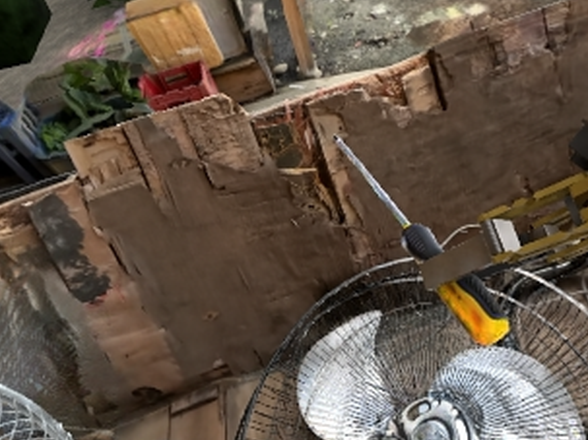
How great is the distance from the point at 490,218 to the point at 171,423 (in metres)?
0.685

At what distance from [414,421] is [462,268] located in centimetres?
32.2

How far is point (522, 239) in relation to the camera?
0.972ft

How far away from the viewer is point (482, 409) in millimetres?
499

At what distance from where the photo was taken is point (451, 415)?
0.498 m

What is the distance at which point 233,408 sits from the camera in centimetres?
73.4

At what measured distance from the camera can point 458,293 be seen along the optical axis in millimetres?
303

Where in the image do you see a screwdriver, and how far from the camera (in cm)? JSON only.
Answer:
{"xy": [476, 297], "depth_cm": 29.6}

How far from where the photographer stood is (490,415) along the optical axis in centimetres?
49.3

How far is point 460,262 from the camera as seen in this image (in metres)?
0.288

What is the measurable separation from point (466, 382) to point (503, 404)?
0.166ft

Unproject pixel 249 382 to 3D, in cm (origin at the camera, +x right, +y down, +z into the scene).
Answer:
(-5.5, 27.6, 75.0)

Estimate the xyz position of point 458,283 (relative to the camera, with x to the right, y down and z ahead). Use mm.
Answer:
(131, 48, 306)

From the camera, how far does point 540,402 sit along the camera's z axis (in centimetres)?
47.5

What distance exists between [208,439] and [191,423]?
4.6cm
